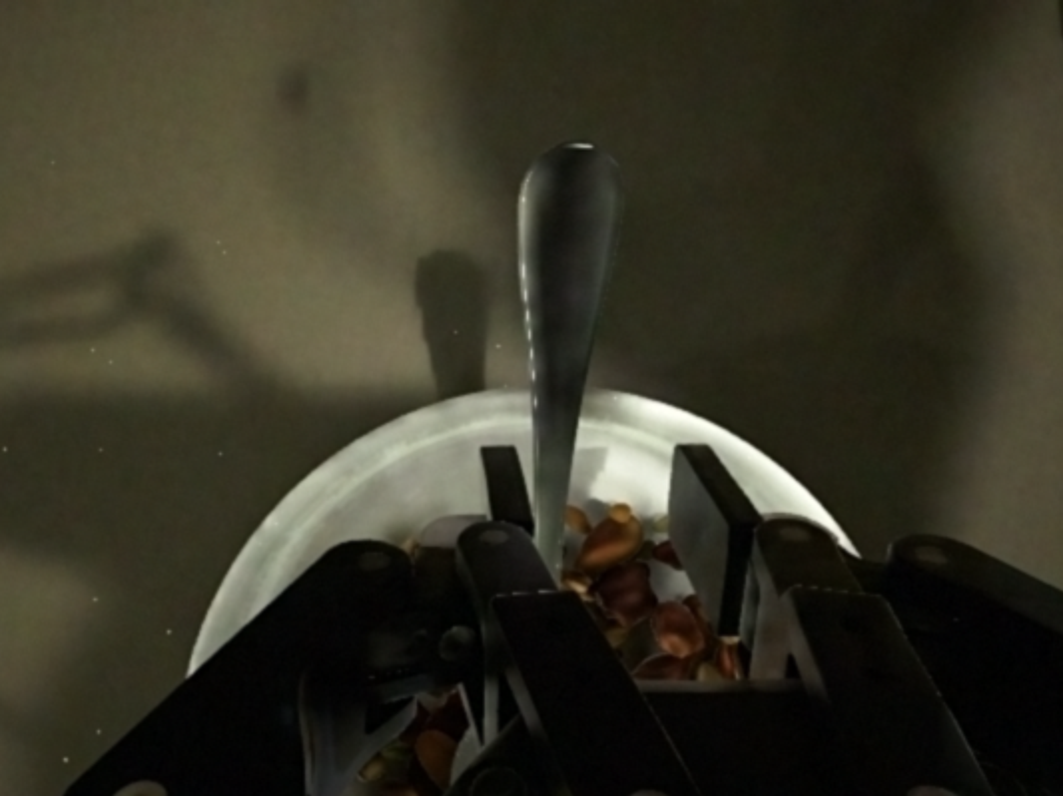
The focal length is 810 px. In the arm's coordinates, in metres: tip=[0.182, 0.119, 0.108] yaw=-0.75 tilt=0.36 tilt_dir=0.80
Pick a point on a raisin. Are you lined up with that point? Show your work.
Raisin: at (617, 583)
Spot straight below the gripper: (555, 468)
Error right in the image ≈ 0.017 m
Error up in the image ≈ -0.032 m
Image right, in the arm's axes = (cos(yaw), sin(yaw)) = (cos(-0.75), sin(-0.75)) = (0.732, -0.682)
Image up, in the arm's axes = (-sin(yaw), cos(yaw)) = (0.682, 0.732)
Move = error right · image right + error up · image up = 0.017 · (0.732, -0.682) + (-0.032) · (0.682, 0.732) = (-0.009, -0.035) m
Target = tip + move = (0.182, 0.119) + (-0.009, -0.035) = (0.173, 0.084) m
Distance to move = √((-0.009)² + (-0.035)²) = 0.036 m
Lined up (within 0.02 m)? 0.036 ≥ 0.02, so no
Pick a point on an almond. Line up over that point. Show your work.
Almond: at (607, 537)
Spot straight below the gripper: (555, 468)
Error right in the image ≈ 0.015 m
Error up in the image ≈ -0.019 m
Image right, in the arm's axes = (cos(yaw), sin(yaw)) = (cos(-0.75), sin(-0.75)) = (0.732, -0.682)
Image up, in the arm's axes = (-sin(yaw), cos(yaw)) = (0.682, 0.732)
Move = error right · image right + error up · image up = 0.015 · (0.732, -0.682) + (-0.019) · (0.682, 0.732) = (-0.002, -0.024) m
Target = tip + move = (0.182, 0.119) + (-0.002, -0.024) = (0.180, 0.095) m
Distance to move = √((-0.002)² + (-0.024)²) = 0.024 m
Lined up to begin with (within 0.02 m)? 0.024 ≥ 0.02, so no
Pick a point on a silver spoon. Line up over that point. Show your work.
Silver spoon: at (553, 234)
Spot straight below the gripper: (555, 468)
Error right in the image ≈ -0.009 m
Error up in the image ≈ 0.052 m
Image right, in the arm's axes = (cos(yaw), sin(yaw)) = (cos(-0.75), sin(-0.75)) = (0.732, -0.682)
Image up, in the arm's axes = (-sin(yaw), cos(yaw)) = (0.682, 0.732)
Move = error right · image right + error up · image up = -0.009 · (0.732, -0.682) + 0.052 · (0.682, 0.732) = (0.029, 0.044) m
Target = tip + move = (0.182, 0.119) + (0.029, 0.044) = (0.211, 0.163) m
Distance to move = √(0.029² + 0.044²) = 0.053 m
Lined up to begin with (within 0.02 m)? 0.053 ≥ 0.02, so no
